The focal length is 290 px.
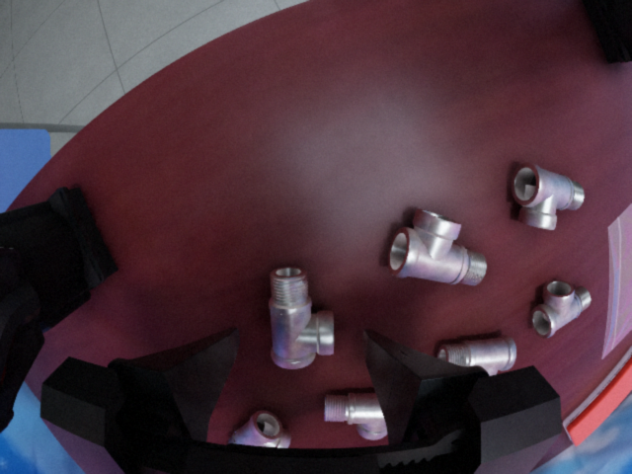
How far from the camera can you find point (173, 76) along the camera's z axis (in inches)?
5.13

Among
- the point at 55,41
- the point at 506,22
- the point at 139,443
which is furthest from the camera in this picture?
the point at 55,41

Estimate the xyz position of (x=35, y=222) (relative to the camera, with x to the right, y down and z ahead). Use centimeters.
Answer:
(-15.4, -0.8, 10.6)

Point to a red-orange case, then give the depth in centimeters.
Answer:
(574, 423), 20.4 centimeters

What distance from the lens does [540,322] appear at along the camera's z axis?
0.17 m

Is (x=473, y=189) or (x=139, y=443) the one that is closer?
(x=139, y=443)

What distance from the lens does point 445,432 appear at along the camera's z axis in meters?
0.07

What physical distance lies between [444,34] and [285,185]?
12.7 cm

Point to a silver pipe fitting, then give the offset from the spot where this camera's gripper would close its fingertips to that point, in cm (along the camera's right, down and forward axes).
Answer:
(410, 251), offset (5.3, -4.8, -2.5)

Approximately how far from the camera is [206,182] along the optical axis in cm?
14.7

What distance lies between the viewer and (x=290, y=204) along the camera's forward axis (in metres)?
0.15

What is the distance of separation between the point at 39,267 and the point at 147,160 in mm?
85

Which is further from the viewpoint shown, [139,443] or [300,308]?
[300,308]

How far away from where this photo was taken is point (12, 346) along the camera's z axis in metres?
0.07

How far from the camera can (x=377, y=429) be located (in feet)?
0.55

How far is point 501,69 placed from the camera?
5.08 inches

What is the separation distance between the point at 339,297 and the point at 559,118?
0.19m

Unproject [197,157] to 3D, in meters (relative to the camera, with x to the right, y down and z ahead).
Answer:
(-0.064, -0.043, 0.143)

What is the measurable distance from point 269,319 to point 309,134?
108mm
